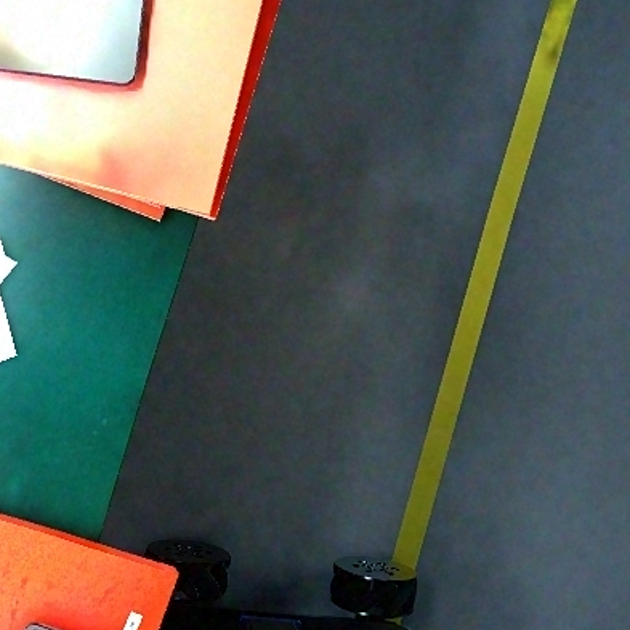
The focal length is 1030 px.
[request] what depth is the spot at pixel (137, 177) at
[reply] 71 cm.
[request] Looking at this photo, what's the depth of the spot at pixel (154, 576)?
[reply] 99 cm.
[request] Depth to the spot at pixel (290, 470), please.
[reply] 179 cm.
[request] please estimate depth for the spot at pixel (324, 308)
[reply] 179 cm.
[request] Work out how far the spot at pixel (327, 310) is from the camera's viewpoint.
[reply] 179 cm.
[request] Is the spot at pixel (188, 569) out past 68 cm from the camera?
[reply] Yep.
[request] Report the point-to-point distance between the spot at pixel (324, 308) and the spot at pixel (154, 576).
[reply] 86 cm.
